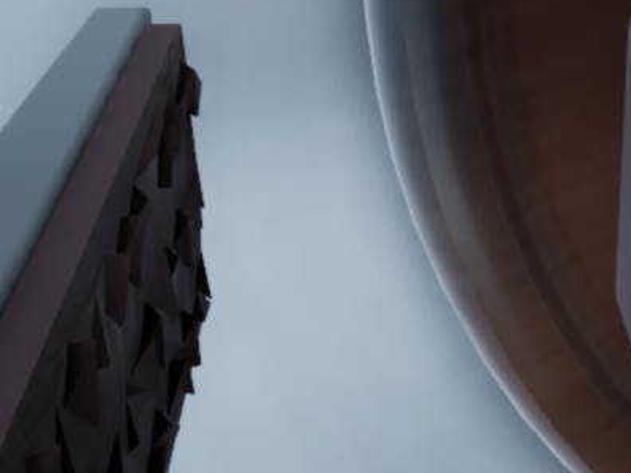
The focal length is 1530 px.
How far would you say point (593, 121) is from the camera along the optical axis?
5.91 inches

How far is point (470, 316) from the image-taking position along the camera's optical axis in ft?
0.478

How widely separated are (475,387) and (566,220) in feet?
0.081

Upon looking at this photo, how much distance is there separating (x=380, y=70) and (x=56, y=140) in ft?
0.242

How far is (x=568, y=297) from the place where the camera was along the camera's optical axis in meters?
0.151

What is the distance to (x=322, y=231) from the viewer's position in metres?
0.158

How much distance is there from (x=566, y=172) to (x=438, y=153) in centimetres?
1.7

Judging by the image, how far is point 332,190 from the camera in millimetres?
157

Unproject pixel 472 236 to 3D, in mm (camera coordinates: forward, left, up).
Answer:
(142, -15, 0)

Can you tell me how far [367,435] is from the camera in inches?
6.40

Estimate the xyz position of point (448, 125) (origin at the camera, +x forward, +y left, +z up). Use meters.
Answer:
(0.139, -0.012, 0.010)

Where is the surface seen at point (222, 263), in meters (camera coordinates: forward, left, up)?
(0.155, 0.009, -0.003)

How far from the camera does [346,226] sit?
15.8cm

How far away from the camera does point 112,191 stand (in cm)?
6.9

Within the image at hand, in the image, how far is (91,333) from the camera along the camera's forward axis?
0.203ft
